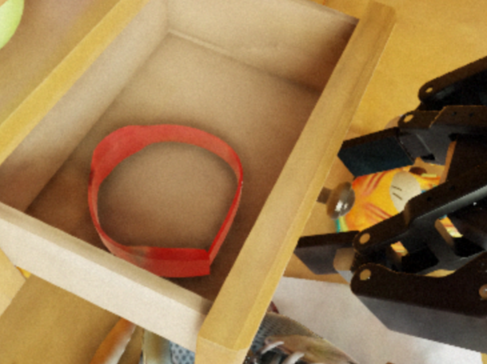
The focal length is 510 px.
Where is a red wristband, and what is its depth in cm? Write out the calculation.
Position in the image: (143, 258)
Edge pixels: (88, 187), (236, 211)
Size in the image = sqrt((236 - 88)**2 + (211 - 187)**2) = 150 px
Real size ~ 7.9 cm
Depth = focal length * real size / size in the image = 510 * 7.9 / 150 = 26.9 cm
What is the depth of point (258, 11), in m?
0.310
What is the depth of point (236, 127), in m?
0.320
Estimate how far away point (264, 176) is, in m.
0.303
